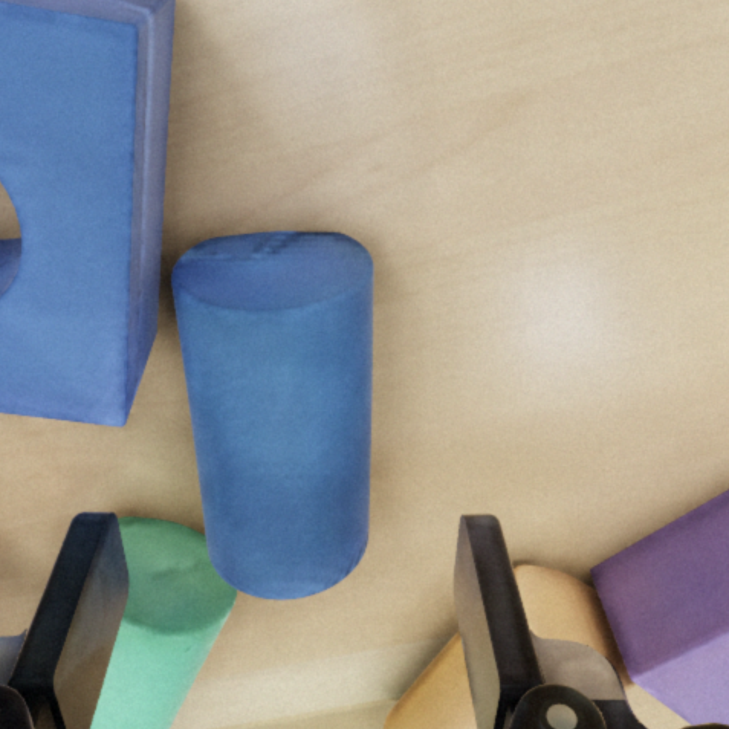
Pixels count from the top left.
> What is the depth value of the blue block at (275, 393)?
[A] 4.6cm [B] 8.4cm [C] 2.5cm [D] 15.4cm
D
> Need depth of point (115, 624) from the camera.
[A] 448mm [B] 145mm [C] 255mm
B
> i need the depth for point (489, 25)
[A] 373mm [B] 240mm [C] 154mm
C
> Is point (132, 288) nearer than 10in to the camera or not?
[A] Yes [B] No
A
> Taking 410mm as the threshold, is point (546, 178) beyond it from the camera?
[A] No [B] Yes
A
